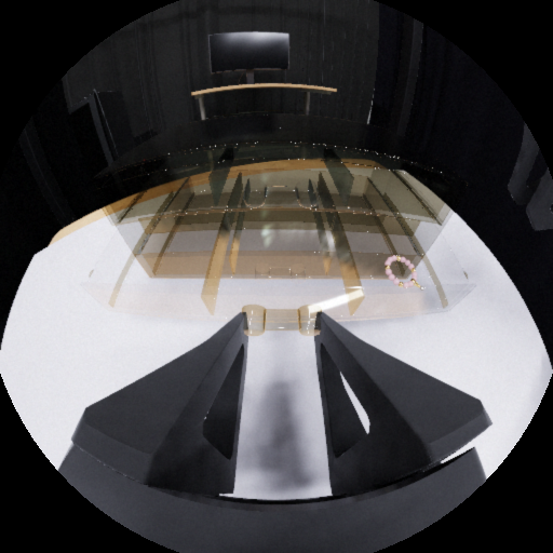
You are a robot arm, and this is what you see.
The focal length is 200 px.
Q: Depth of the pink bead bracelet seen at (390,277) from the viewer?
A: 110 mm.
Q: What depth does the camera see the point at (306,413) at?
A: 99 mm.
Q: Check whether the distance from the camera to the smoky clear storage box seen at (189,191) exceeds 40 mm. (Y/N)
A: Y.
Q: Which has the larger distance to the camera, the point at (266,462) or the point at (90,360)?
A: The point at (90,360).
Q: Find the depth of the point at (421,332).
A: 127 mm.
